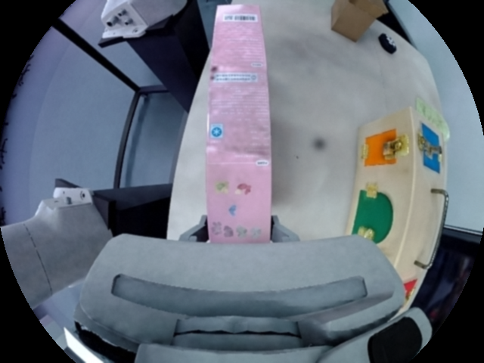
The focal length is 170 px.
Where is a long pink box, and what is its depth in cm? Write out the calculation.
Location: (239, 102)
Edge pixels: (207, 124), (270, 124)
Size in pixels = 270 - 207 = 63 px
True size ≈ 5.0 cm
Depth = focal length · true size / size in pixels = 170 · 5.0 / 63 = 13.5 cm
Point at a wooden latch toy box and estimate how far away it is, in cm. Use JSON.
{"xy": [407, 143], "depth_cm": 14.0}
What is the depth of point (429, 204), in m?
0.131
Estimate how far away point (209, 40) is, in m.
1.002
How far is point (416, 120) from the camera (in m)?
0.128
